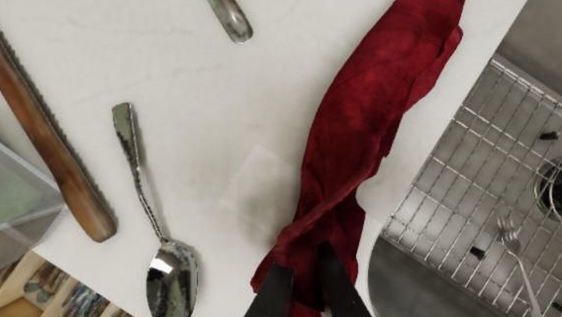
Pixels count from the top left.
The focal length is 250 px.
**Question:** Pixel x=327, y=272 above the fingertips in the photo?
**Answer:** No.

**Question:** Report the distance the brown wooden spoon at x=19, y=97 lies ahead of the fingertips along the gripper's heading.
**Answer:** Still 9.1 cm.

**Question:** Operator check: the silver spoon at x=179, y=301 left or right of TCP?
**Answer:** Hmm, left.

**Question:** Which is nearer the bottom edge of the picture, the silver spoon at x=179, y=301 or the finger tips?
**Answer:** The silver spoon at x=179, y=301 is nearer the bottom of the picture than the finger tips.

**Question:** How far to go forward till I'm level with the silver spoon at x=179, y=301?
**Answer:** 2.4 cm from the fingertips.

